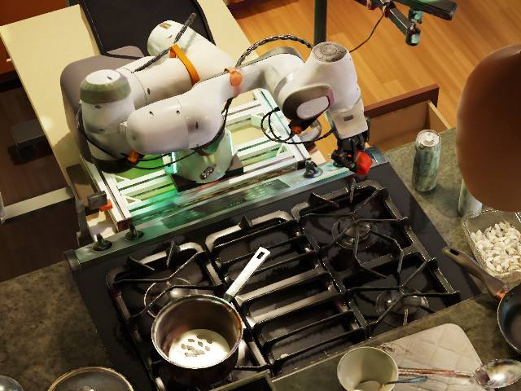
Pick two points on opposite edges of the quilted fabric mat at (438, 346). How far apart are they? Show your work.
True size ≈ 17.7 cm
Edge pixels: (382, 342), (474, 349)
Size in the image = √((474 - 382)² + (349 - 342)²) = 92 px
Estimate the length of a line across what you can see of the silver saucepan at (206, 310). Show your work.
True size ≈ 15.2 cm
Edge pixels: (172, 300), (242, 322)
Size in the image = √((242 - 172)² + (322 - 300)²) = 73 px
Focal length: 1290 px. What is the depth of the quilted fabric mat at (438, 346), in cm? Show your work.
Distance = focal length · true size / size in the image = 1290 · 17.7 / 92 = 248.2 cm
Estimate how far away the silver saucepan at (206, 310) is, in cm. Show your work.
Distance = focal length · true size / size in the image = 1290 · 15.2 / 73 = 268.6 cm
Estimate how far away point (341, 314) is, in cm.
270.0
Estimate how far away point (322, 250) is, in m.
2.824
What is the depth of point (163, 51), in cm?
278.2
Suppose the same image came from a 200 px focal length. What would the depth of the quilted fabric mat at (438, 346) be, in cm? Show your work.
Distance = focal length · true size / size in the image = 200 · 17.7 / 92 = 38.5 cm
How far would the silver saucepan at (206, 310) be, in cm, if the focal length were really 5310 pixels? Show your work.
Distance = focal length · true size / size in the image = 5310 · 15.2 / 73 = 1105.6 cm
